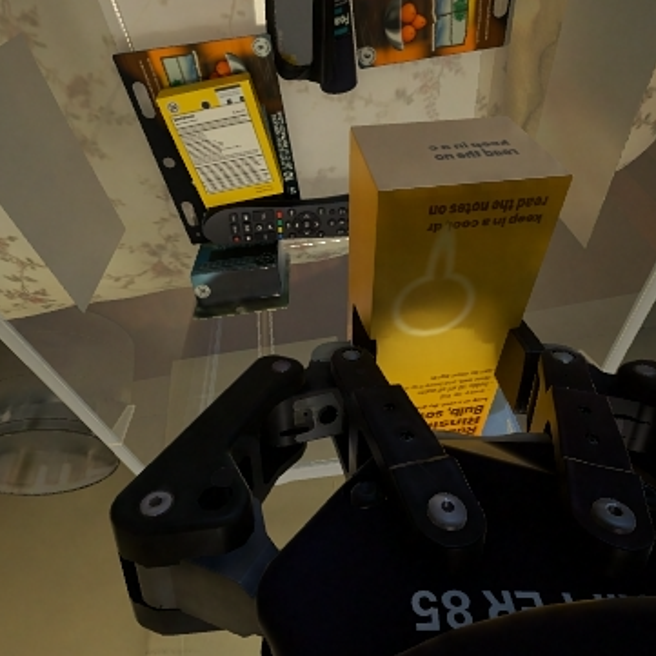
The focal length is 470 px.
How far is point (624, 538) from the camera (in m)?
0.068
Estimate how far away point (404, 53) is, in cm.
40.0
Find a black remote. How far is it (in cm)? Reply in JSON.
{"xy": [244, 222], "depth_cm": 47.4}
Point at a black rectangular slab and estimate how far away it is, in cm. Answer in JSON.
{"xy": [306, 42], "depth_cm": 37.4}
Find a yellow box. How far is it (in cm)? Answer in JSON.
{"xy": [238, 133], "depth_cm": 41.3}
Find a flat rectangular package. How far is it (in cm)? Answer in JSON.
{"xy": [220, 59], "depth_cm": 38.9}
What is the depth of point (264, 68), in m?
0.397
